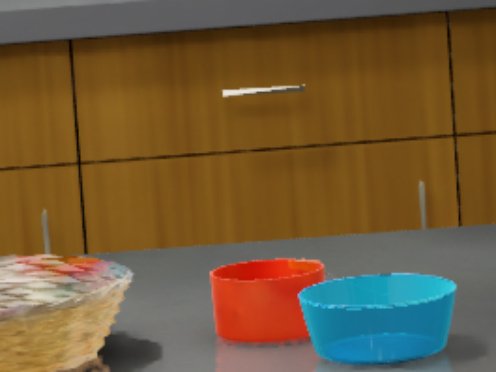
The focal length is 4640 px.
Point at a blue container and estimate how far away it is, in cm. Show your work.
Location: (373, 313)
Opposite edges: (305, 319), (451, 319)
Span in pixels = 451 - 305 = 146 px
Physical span: about 10.7 cm
Distance = focal length * physical span / span in pixels = 4640 * 10.7 / 146 = 340.1 cm
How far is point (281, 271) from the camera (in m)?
3.577
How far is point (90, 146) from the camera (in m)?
5.516
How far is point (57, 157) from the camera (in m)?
5.519
